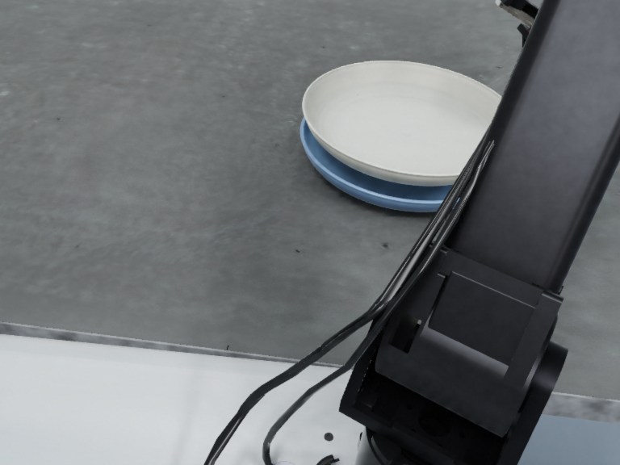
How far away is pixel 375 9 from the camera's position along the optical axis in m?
0.875

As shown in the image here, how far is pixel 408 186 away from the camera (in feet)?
1.795

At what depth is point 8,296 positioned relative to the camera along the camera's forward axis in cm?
42.1

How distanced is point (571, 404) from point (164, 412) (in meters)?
0.264

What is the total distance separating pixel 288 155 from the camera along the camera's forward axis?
0.578 m

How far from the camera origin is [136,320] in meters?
0.414

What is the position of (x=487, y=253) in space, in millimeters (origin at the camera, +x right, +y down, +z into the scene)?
(73, 9, 251)

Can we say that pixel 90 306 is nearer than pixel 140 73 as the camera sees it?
Yes

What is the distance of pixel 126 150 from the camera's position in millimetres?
563

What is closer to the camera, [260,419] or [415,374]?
[415,374]

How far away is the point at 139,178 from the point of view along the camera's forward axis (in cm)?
53.3

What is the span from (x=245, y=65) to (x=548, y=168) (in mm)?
527

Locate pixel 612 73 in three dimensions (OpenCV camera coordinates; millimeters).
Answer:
(115, -61, 232)

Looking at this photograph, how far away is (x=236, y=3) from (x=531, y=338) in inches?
28.88

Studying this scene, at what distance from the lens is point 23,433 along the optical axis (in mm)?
342

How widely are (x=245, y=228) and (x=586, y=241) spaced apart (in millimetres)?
290

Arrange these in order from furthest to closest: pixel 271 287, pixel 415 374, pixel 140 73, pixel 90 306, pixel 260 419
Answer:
pixel 140 73
pixel 271 287
pixel 90 306
pixel 260 419
pixel 415 374

